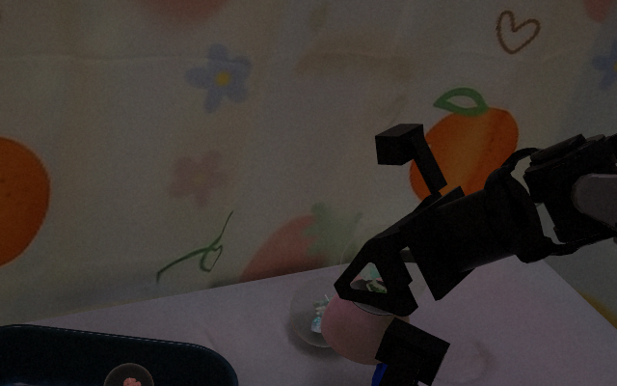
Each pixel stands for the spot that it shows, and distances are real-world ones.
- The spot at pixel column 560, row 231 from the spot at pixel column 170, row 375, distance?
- 403 millimetres
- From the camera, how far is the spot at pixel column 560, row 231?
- 571 millimetres
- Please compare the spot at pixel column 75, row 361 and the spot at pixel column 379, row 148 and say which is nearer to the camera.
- the spot at pixel column 379, row 148
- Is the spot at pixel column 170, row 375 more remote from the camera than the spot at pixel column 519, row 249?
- yes
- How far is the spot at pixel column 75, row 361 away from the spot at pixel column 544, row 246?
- 444 millimetres
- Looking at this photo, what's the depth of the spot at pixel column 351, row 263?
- 660 millimetres
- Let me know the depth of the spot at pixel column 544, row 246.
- 610 millimetres
